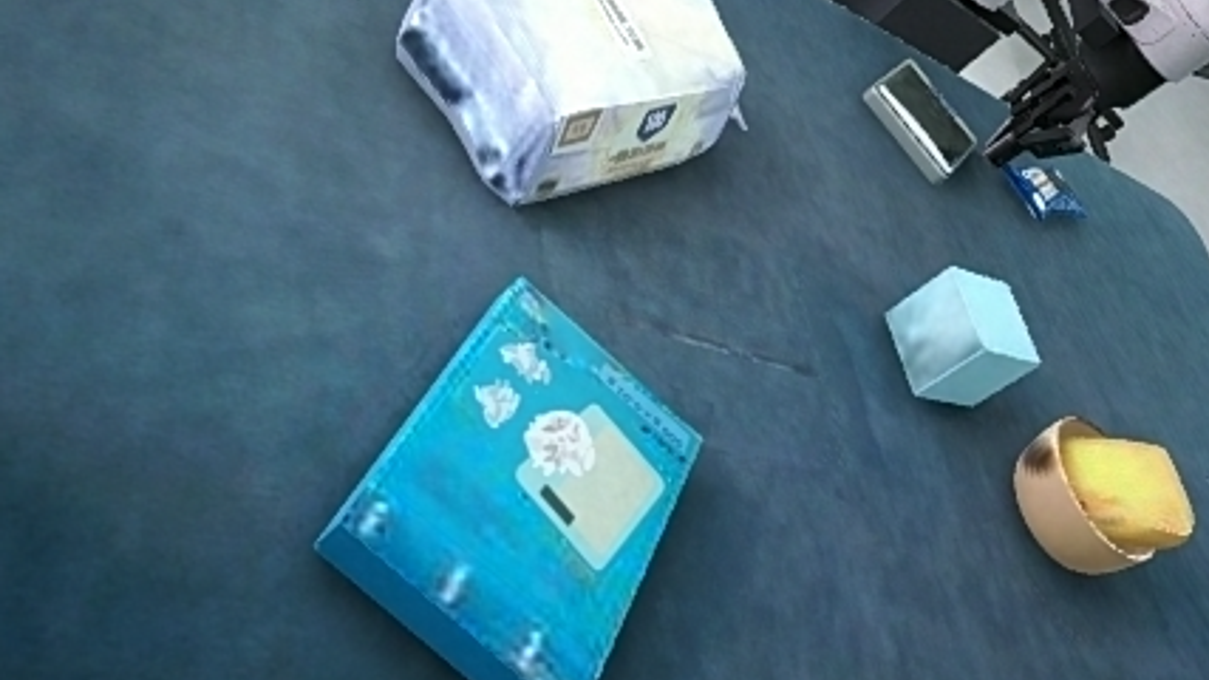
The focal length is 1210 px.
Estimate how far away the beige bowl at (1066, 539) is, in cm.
86.0
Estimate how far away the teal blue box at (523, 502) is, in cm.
55.4
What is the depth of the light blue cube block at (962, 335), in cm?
91.0
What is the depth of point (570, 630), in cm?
52.6
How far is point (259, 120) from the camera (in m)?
0.589
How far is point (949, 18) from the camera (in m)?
1.380
